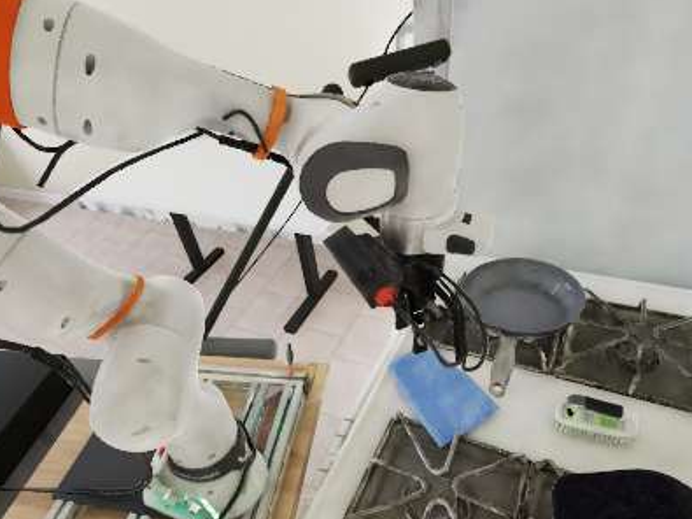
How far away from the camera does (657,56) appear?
30.39 inches

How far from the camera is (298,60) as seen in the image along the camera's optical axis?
7.320 ft

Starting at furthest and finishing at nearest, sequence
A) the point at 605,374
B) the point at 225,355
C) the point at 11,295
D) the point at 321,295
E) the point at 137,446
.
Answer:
the point at 321,295 → the point at 225,355 → the point at 605,374 → the point at 137,446 → the point at 11,295

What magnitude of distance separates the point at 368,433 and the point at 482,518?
0.203 m

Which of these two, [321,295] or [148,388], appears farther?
[321,295]

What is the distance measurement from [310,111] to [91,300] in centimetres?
31.8

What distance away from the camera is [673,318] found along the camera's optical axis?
861mm

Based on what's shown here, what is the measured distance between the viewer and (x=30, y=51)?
13.53 inches

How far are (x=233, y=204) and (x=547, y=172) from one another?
1180 millimetres

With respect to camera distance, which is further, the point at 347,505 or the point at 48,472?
the point at 48,472

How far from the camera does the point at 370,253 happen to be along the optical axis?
533 millimetres

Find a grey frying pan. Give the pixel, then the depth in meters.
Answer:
(531, 312), 0.848 meters

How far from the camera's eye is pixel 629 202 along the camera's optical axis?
0.898m

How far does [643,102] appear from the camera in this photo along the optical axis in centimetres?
80.9

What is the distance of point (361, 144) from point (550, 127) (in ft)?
1.867

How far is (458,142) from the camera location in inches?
18.88

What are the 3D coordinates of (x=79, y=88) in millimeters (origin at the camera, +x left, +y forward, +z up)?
(213, 359, 129)

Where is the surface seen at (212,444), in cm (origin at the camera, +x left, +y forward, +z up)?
(19.7, 59.7, -27.0)
